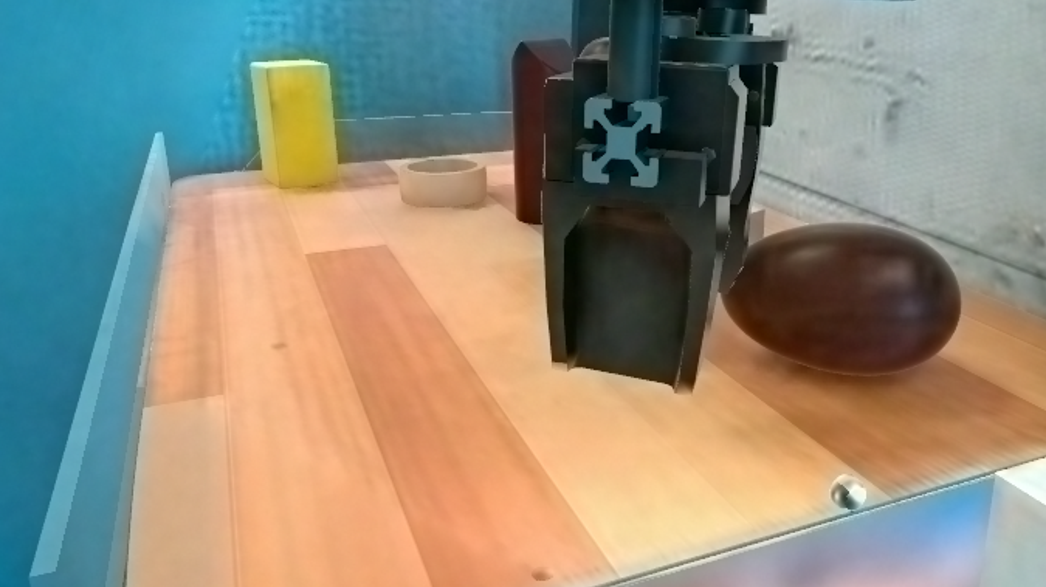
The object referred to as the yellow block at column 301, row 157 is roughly 61 millimeters long.
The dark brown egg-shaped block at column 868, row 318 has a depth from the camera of 211 millimeters.
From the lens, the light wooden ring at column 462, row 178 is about 402 millimeters away.
